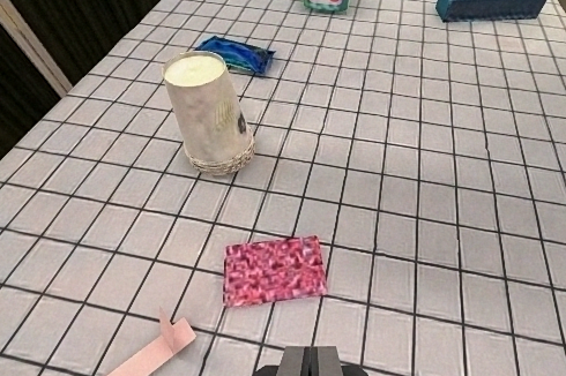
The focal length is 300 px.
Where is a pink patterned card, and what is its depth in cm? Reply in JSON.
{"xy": [291, 276], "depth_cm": 25.6}
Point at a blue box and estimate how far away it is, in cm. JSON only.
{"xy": [462, 14], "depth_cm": 48.7}
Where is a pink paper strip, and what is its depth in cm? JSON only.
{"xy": [151, 358], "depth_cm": 22.1}
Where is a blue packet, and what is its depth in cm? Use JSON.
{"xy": [259, 65], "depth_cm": 41.1}
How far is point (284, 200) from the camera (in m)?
0.302
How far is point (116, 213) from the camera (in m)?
0.291
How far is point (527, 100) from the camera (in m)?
0.391
